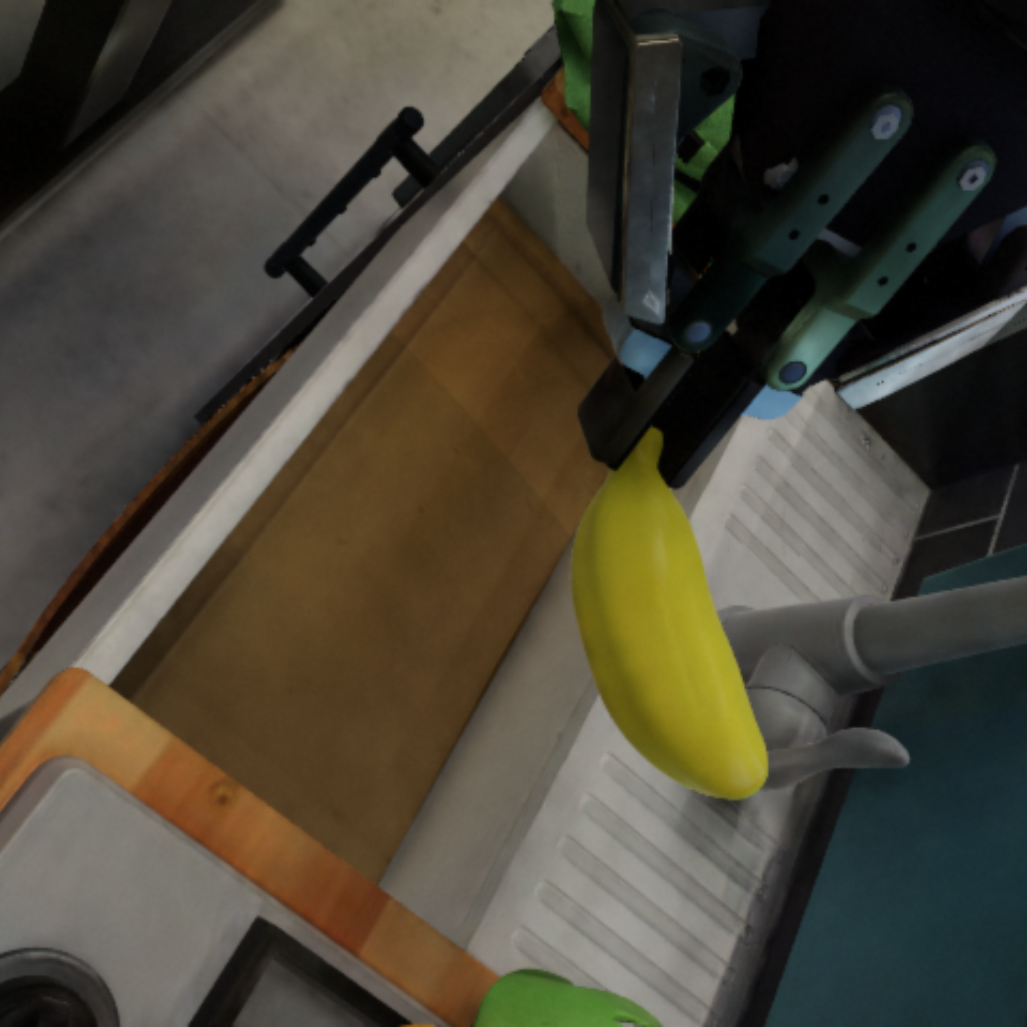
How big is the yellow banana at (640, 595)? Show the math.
True size ~ 8.0 cm
Endpoints: (603, 483), (706, 795)
Size in the image = sqrt((706 - 603)**2 + (795 - 483)**2) = 329 px
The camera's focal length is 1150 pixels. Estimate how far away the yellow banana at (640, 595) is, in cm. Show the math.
Distance = focal length * true size / size in the image = 1150 * 8.0 / 329 = 28.0 cm
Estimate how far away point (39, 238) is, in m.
0.957
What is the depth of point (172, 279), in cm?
101.4
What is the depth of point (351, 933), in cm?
36.6
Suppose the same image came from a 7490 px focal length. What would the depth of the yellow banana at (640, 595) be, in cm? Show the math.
Distance = focal length * true size / size in the image = 7490 * 8.0 / 329 = 182.1 cm
